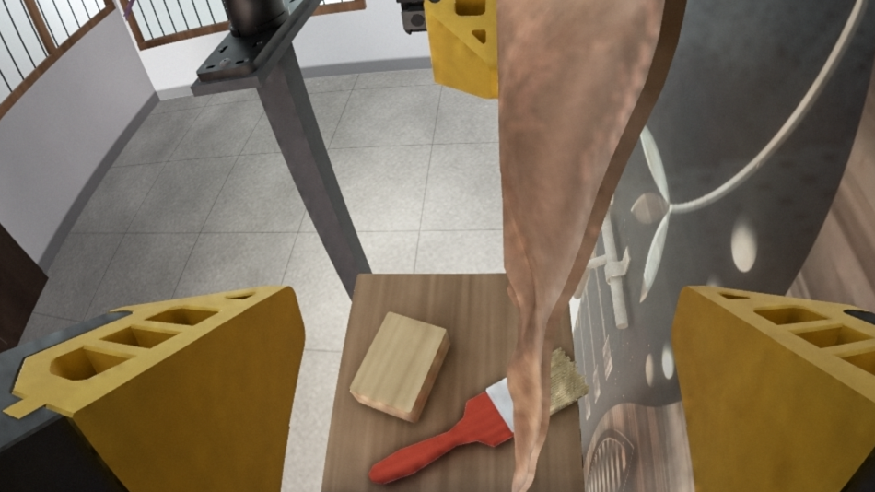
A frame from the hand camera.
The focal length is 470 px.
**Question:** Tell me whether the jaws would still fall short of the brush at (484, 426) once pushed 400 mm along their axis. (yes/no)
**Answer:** No

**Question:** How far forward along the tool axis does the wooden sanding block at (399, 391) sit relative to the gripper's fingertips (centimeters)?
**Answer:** 19.7 cm

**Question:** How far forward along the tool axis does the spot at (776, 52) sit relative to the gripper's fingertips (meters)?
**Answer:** 0.178 m

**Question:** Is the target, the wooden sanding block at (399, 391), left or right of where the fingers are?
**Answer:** Left

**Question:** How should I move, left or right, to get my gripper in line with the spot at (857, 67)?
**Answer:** Right

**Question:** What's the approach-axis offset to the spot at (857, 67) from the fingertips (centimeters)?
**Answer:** 10.2 cm

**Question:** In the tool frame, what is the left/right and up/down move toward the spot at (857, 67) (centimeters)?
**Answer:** 16.7 cm right / 4.5 cm up

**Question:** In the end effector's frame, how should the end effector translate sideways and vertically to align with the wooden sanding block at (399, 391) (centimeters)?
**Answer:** 8.0 cm left / 24.7 cm down

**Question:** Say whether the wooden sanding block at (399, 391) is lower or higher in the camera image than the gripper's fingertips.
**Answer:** Lower

